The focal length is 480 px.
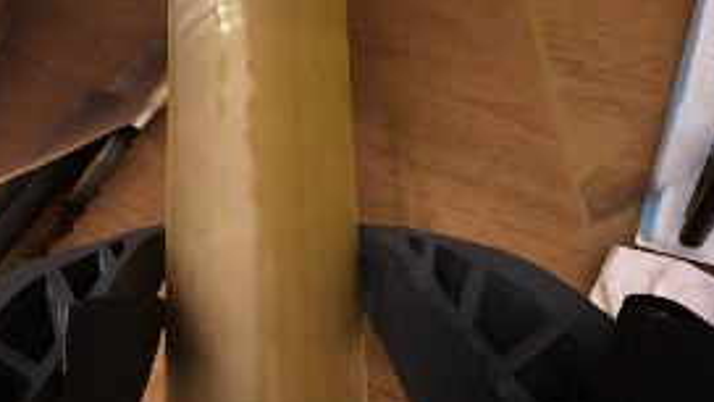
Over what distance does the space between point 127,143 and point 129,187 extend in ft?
0.058

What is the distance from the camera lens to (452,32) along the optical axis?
191mm

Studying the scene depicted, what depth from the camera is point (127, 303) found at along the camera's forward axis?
0.076m

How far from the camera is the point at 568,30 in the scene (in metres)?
0.195

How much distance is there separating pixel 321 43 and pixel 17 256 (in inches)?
5.63

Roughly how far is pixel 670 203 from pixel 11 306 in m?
0.201

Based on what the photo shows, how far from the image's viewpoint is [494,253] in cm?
9.7

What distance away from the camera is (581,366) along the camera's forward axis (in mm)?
74

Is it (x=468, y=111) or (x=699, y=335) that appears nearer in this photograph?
(x=699, y=335)

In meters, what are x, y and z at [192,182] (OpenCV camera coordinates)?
(-0.033, -0.004, 0.091)

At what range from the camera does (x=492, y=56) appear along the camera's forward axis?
0.630 feet

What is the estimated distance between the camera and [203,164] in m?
0.090

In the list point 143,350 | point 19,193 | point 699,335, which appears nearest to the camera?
point 699,335

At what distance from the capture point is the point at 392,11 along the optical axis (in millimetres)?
188

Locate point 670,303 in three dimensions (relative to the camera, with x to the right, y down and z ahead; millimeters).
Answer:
(38, 12, 71)

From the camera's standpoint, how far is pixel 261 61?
0.293 feet

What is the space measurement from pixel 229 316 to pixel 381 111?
119mm

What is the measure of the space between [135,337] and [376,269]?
47 mm

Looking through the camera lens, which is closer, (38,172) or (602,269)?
(38,172)

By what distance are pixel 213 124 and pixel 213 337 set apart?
0.040 meters

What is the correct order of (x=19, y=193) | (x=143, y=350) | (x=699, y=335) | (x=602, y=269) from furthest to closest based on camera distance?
(x=602, y=269) > (x=19, y=193) > (x=143, y=350) > (x=699, y=335)

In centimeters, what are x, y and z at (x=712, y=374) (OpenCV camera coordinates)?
(3.4, 1.7, 5.9)
